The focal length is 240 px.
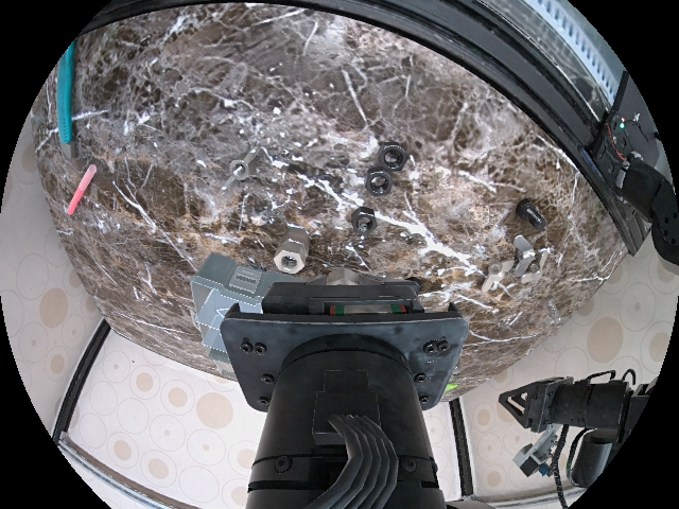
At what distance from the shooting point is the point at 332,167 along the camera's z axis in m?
0.178

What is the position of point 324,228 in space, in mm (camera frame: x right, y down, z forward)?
(-14, -24, 216)

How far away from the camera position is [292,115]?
151 millimetres

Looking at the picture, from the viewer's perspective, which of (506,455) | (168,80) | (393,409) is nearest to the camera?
(393,409)

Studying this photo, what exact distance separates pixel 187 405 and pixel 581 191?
0.891 metres

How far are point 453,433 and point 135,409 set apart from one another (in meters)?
0.988

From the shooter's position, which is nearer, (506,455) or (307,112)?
(307,112)

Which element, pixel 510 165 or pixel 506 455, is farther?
pixel 506 455

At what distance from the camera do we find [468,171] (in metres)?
0.173

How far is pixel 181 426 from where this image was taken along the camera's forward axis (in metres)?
0.396

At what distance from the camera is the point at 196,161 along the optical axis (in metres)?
0.171

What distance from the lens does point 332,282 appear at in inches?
6.86

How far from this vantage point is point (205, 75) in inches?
4.89

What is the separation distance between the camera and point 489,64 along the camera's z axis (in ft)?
0.386

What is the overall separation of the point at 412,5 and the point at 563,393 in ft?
1.375

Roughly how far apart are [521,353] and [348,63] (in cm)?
65.2

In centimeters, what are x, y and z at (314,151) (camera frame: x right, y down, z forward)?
(-1.9, -8.0, 17.0)
